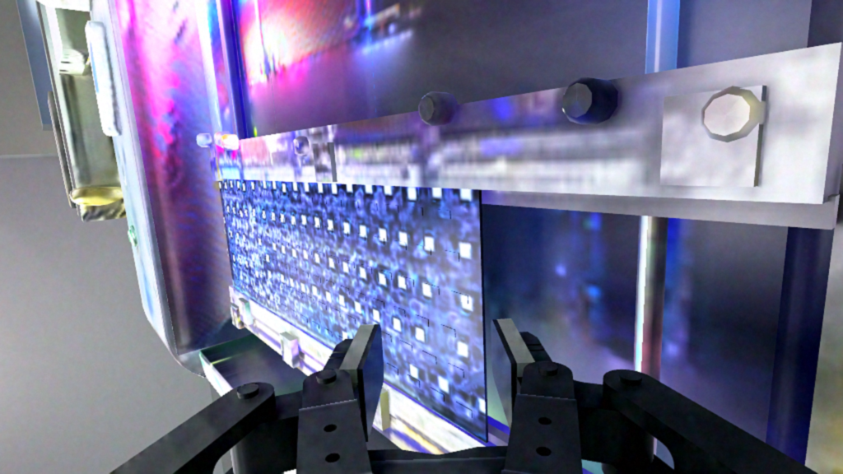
From the fingertips, the distance to the surface at <306, 311> comes to 22 centimetres.
Counting only the direction the gripper points, the surface at <426, 378> is ahead of the jaw tips by 8 centimetres.
For the fingers to point right at the surface at <426, 378>, the wrist-cam view says move down.
Seen from the camera, the surface at <432, 330> lies at a depth of 23 centimetres.
